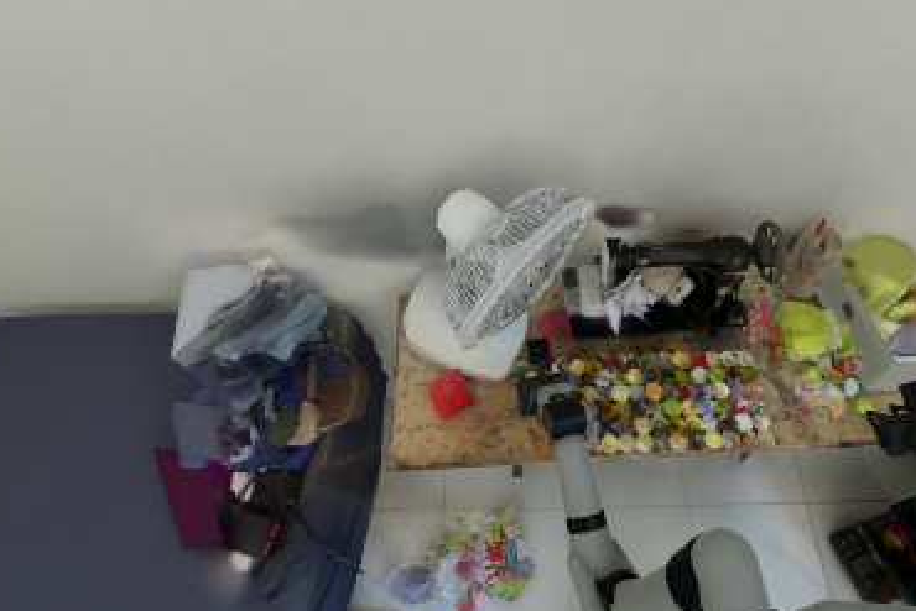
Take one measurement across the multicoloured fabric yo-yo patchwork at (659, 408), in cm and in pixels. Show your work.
Physical size: about 19.1 cm
Opposite edges: (658, 358), (661, 449)
Apparent size = sqrt((661 - 658)^2 + (449 - 358)^2) = 91 px
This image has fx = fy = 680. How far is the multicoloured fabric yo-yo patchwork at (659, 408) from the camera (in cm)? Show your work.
Depth = focal length * physical size / apparent size = 680 * 19.1 / 91 = 142.7 cm
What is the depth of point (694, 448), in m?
1.353
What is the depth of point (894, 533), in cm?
172.0
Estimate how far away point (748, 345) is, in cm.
149.7
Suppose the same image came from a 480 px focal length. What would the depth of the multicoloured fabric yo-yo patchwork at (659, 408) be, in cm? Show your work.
Depth = focal length * physical size / apparent size = 480 * 19.1 / 91 = 100.7 cm
